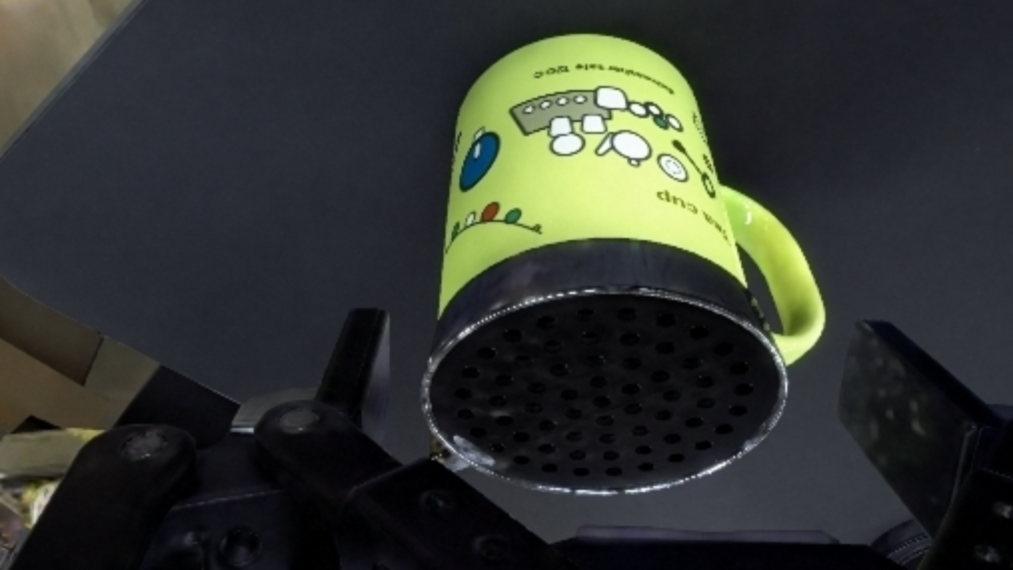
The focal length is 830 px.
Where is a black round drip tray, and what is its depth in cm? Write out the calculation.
Position in the image: (566, 371)
Opposite edges: (426, 367), (786, 367)
Apparent span = 786 - 426 = 360 px
True span ≈ 8.5 cm
Depth = focal length · true span / apparent span = 830 · 8.5 / 360 = 19.6 cm
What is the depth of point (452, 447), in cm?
22.1
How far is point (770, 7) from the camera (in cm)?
25.4
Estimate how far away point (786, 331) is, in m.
0.267
